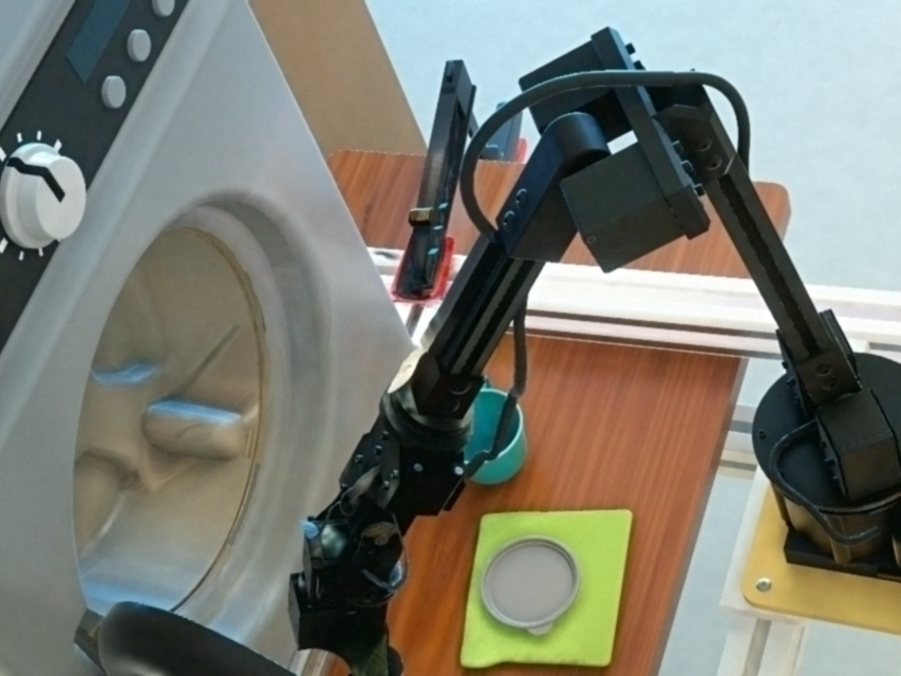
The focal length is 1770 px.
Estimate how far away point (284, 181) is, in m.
1.030
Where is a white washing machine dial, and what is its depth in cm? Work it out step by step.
Location: (36, 212)
Opposite edges: (41, 143), (41, 248)
Apparent span = 248 - 143 = 105 px
True span ≈ 5.0 cm
Depth = focal length × true span / apparent span = 1770 × 5.0 / 105 = 84.3 cm
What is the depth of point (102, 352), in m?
1.106
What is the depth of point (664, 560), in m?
1.111
